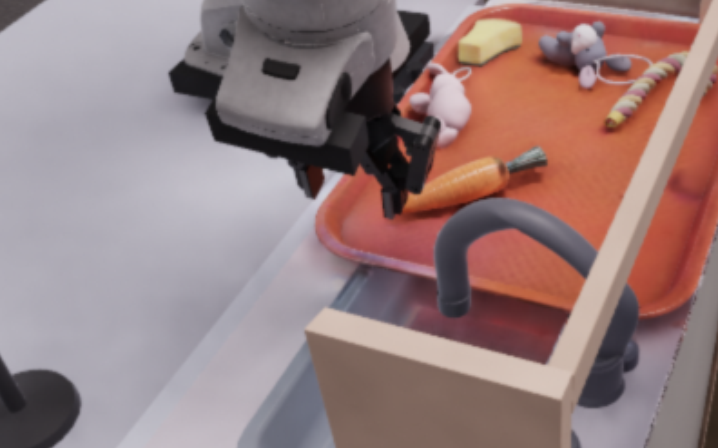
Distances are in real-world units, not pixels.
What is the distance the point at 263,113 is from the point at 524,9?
538mm

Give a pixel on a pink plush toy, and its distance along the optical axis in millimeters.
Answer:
[443, 107], 852 millimeters

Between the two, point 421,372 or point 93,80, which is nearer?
point 421,372

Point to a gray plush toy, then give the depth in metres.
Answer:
[577, 49], 0.896 metres

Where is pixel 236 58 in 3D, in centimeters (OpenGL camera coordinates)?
(-6.8, 9.2, -54.5)

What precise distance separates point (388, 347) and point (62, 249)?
1.904 feet

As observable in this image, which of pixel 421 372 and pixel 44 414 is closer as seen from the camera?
pixel 421 372

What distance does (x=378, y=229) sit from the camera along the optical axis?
2.542ft

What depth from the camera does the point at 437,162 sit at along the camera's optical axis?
83.3 centimetres

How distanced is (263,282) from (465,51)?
0.334 meters

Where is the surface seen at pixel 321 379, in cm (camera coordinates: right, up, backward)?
(-1.3, -5.5, -33.5)

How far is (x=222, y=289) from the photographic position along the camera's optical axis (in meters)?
0.761

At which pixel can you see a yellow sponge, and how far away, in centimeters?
(499, 29), 94.6 centimeters

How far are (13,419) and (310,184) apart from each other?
0.867ft

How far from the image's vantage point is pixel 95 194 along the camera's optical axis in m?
0.882

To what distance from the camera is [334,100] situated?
535 millimetres

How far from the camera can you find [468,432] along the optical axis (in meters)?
0.315

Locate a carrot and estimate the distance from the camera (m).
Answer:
(466, 184), 0.767 m

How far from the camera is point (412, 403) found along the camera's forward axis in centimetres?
31.9

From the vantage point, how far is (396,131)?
63.5 cm

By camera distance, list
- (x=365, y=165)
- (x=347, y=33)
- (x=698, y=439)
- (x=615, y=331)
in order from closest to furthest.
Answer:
1. (x=347, y=33)
2. (x=615, y=331)
3. (x=365, y=165)
4. (x=698, y=439)
